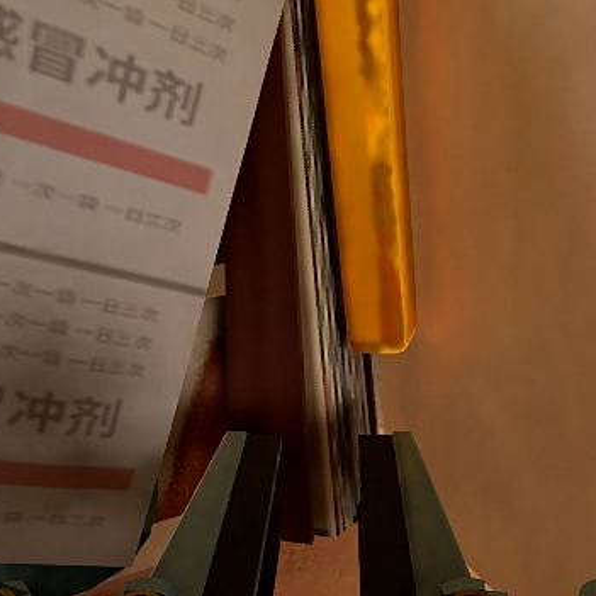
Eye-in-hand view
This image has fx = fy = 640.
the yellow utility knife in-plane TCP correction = 6 millimeters to the right and 86 millimeters up.
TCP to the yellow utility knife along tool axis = 19 millimeters.
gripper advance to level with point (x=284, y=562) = 21 millimeters.
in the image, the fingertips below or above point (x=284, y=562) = Above.
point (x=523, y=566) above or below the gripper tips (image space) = Below.
